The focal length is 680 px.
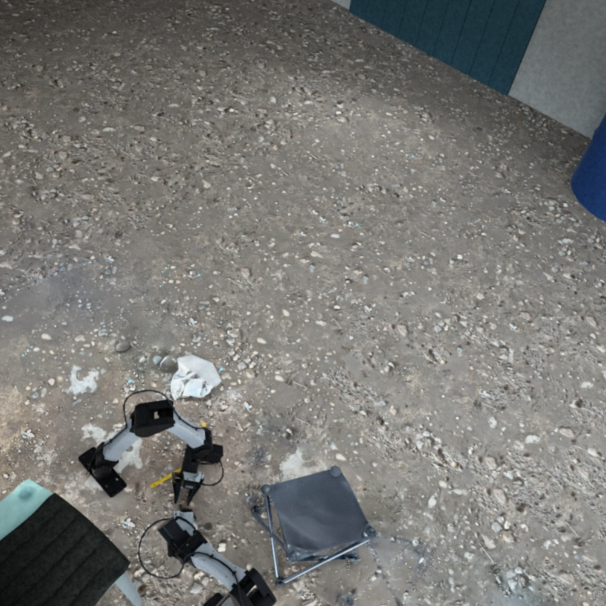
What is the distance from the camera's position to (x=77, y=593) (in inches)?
72.67

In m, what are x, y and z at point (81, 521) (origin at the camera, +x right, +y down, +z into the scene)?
(-0.639, 0.634, 1.967)

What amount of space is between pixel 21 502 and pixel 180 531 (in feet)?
1.57

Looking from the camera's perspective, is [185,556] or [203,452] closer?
[185,556]

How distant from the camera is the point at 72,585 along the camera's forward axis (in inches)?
73.08

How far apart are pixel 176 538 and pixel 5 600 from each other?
1.536 feet

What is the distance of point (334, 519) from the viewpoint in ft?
7.29

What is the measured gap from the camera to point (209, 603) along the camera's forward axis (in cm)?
213.8

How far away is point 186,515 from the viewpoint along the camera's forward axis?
6.888 ft

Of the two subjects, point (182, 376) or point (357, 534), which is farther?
point (182, 376)

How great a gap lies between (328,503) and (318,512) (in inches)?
1.87

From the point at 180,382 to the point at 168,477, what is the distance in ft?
1.27

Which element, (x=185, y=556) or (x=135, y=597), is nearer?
(x=185, y=556)

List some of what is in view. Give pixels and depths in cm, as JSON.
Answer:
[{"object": "folding camp stool", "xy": [304, 521], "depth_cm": 220.0}, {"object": "crumpled white sheet", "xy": [192, 367], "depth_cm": 268.5}]

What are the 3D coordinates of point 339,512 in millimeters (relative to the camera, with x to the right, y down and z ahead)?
(119, 691, 2236)

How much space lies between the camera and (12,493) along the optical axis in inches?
79.12

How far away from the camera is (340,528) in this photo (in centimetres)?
219.7

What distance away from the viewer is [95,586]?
1.86 m
